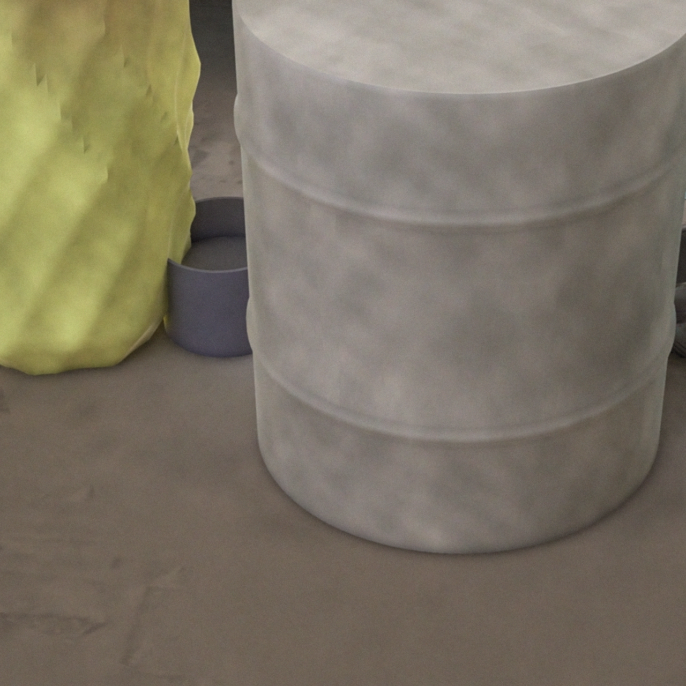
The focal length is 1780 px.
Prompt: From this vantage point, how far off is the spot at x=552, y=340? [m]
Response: about 1.42 m

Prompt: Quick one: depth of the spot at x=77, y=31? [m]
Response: about 1.52 m

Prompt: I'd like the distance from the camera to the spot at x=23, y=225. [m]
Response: about 1.62 m

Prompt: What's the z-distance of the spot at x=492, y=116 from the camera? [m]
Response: about 1.29 m

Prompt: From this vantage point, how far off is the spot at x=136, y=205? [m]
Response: about 1.64 m

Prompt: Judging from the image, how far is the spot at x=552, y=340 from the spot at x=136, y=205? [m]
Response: about 0.44 m

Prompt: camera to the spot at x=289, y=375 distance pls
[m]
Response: about 1.52 m

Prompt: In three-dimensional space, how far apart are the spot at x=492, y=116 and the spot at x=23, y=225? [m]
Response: about 0.52 m

